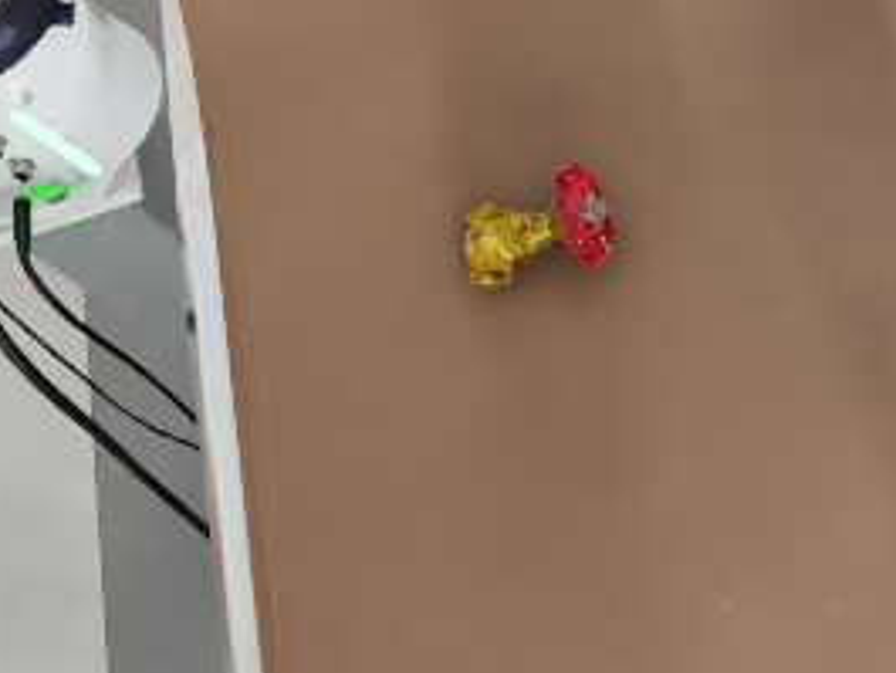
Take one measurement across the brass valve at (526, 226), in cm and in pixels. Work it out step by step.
Physical size ~ 7.6 cm
Endpoints: (466, 239), (608, 209)
Apparent size = sqrt((608 - 466)**2 + (239 - 209)**2) = 145 px
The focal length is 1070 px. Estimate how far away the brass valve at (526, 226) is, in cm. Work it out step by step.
Distance = focal length * physical size / apparent size = 1070 * 7.6 / 145 = 56.1 cm
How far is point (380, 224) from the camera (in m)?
0.59
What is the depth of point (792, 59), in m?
0.57
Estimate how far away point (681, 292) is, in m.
0.55
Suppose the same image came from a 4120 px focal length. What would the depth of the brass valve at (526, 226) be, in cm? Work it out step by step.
Distance = focal length * physical size / apparent size = 4120 * 7.6 / 145 = 215.9 cm
